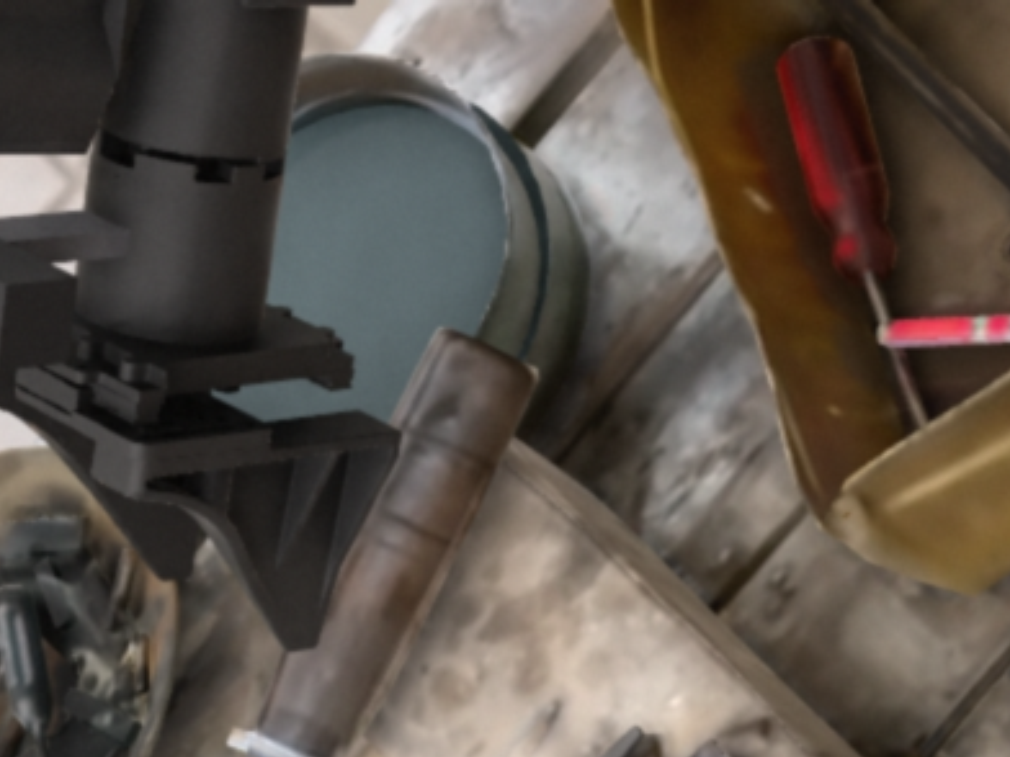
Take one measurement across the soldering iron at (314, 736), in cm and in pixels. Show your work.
Real size ≈ 3.1 cm
Edges: (260, 709), (348, 754)
Size in pixels = √((348 - 260)² + (754 - 709)²) = 99 px
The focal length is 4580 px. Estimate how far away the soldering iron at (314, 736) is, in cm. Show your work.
Depth = focal length · real size / size in pixels = 4580 · 3.1 / 99 = 143.4 cm
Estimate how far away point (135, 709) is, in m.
1.571
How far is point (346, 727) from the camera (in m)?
1.429
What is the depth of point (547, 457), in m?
1.531
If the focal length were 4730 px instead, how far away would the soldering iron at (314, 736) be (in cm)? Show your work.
Depth = focal length · real size / size in pixels = 4730 · 3.1 / 99 = 148.1 cm
